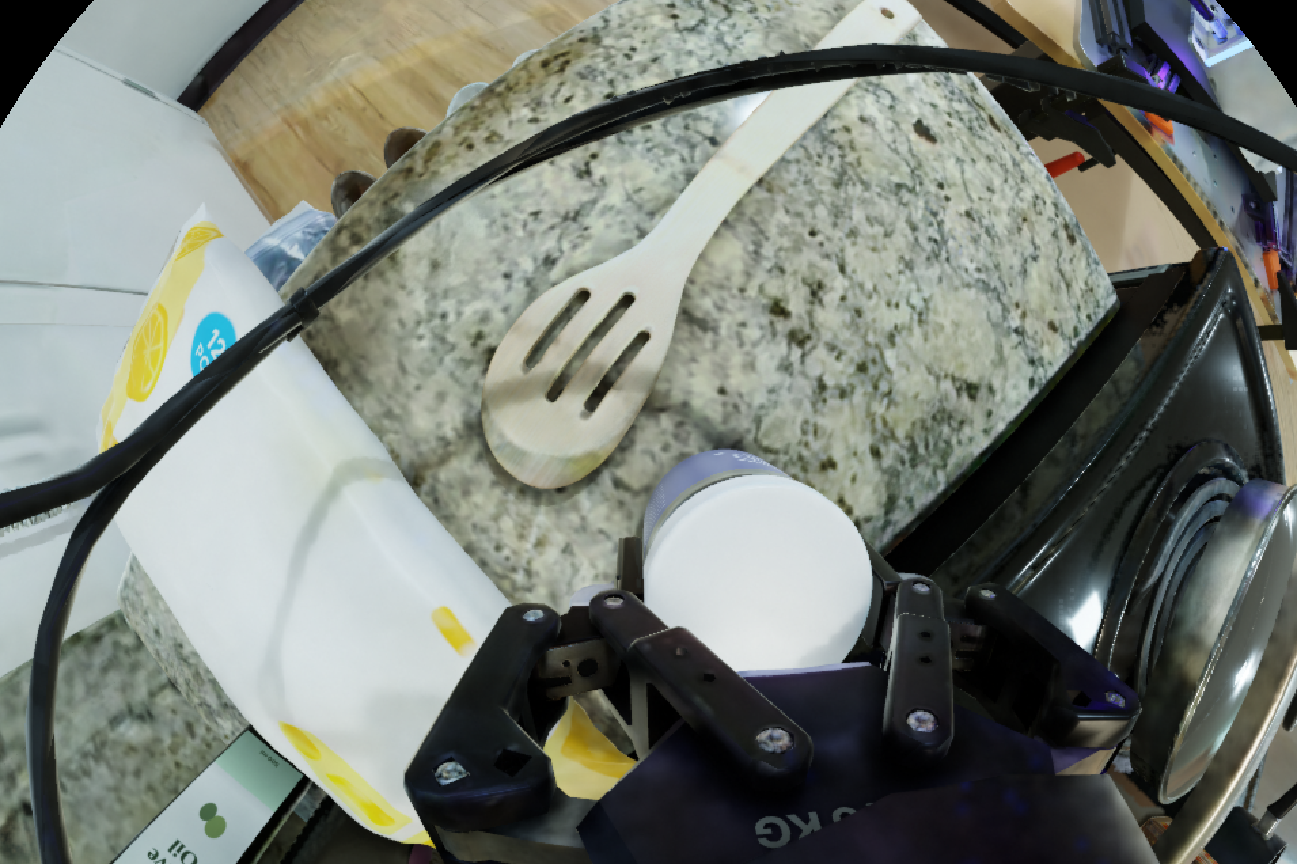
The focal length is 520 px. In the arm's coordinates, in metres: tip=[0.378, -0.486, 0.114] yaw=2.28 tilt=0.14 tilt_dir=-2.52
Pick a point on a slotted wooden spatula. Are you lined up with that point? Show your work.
Slotted wooden spatula: at (560, 439)
Where the gripper would land: (718, 523)
Error right in the image ≈ -0.062 m
Error up in the image ≈ 0.038 m
Image right, in the arm's axes = (cos(yaw), sin(yaw)) = (cos(2.28), sin(2.28)) = (-0.651, 0.759)
Image up, in the arm's axes = (-sin(yaw), cos(yaw)) = (-0.759, -0.651)
Move = error right × image right + error up × image up = -0.062 × (-0.651, 0.759) + 0.038 × (-0.759, -0.651) = (0.012, -0.072) m
New position = tip + move = (0.378, -0.486) + (0.012, -0.072) = (0.390, -0.558) m
Length of the move = √(0.012² + (-0.072)²) = 0.073 m
Lined up (within 0.02 m)? 0.073 ≥ 0.02, so no
